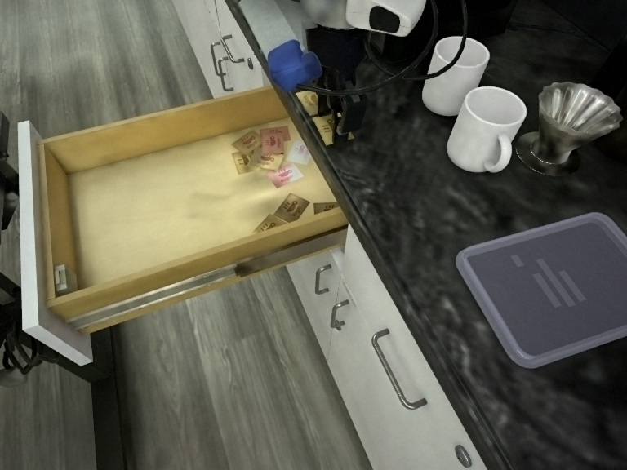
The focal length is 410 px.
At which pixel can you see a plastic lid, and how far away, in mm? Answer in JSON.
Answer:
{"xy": [575, 308], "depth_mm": 461}

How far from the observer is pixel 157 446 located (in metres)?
1.15

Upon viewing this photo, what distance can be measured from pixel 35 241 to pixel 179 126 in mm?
328

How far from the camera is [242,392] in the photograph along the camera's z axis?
1.24 m

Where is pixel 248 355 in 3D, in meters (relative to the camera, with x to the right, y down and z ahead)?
(-0.207, 0.385, 1.300)

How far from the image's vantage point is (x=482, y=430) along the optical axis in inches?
15.54

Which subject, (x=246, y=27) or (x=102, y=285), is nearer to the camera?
(x=102, y=285)

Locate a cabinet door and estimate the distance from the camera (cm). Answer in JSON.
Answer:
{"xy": [205, 69], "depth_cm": 178.4}

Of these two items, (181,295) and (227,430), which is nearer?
(181,295)

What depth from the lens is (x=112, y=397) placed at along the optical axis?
1143mm

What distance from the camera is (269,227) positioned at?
0.70m

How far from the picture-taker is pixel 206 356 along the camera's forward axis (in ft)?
4.25

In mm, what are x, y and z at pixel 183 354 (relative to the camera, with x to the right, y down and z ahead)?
(-415, 381, 1297)

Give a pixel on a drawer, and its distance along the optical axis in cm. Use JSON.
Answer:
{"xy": [148, 245], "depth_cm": 68.2}

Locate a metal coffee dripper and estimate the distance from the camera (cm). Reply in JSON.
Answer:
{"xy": [576, 125], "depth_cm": 56.8}

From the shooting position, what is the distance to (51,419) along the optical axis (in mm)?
1185

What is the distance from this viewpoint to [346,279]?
2.296 ft

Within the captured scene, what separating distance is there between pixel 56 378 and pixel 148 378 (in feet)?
0.91

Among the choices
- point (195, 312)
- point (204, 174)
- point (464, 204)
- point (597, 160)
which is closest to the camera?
point (464, 204)

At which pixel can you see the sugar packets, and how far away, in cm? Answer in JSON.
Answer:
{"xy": [301, 154], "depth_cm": 79.9}

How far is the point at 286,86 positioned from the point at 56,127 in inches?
74.19

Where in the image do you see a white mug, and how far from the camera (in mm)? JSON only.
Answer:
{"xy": [479, 110], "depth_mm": 570}

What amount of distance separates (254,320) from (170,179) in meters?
0.72
